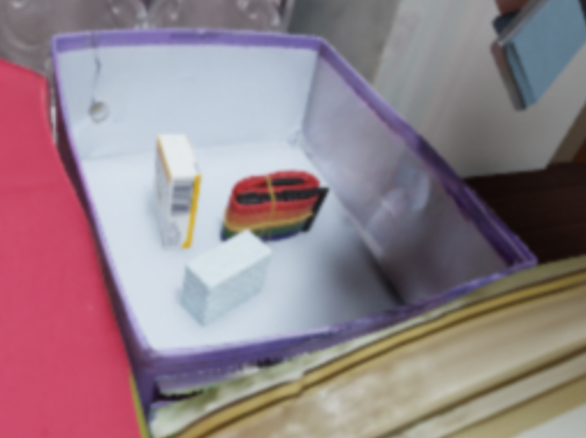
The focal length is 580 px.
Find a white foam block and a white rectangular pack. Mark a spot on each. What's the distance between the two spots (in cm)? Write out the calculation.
White foam block: pixel (244, 263), depth ≈ 39.1 cm
White rectangular pack: pixel (167, 209), depth ≈ 42.1 cm
Gap in the image plane ≈ 6.8 cm
Depth gap = 42.1 − 39.1 = 3.0 cm
Distance = √(gap in the image plane² + depth gap²) = √(6.8² + 3.0²) = 7.4 cm
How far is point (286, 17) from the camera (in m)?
1.138
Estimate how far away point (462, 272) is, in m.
0.400
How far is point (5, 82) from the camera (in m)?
0.395
